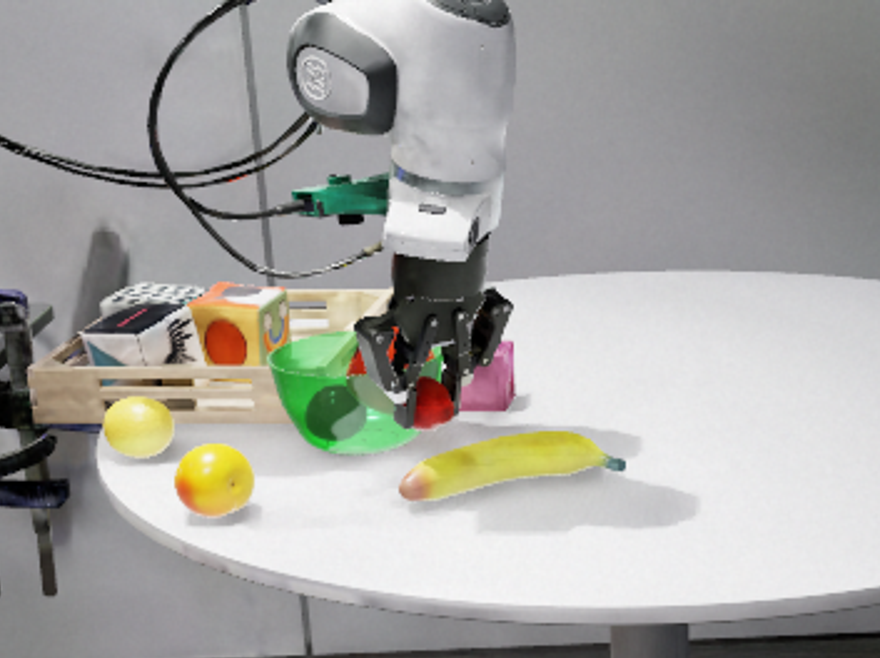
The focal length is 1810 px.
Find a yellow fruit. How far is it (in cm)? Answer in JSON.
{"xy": [205, 467], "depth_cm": 140.0}
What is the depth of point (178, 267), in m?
2.695
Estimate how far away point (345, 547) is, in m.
1.358
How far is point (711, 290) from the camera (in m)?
2.072
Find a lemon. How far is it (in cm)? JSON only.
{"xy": [145, 427], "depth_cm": 154.8}
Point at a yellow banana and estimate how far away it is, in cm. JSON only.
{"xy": [544, 449], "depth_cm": 147.0}
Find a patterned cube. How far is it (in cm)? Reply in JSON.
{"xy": [125, 345], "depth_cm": 165.8}
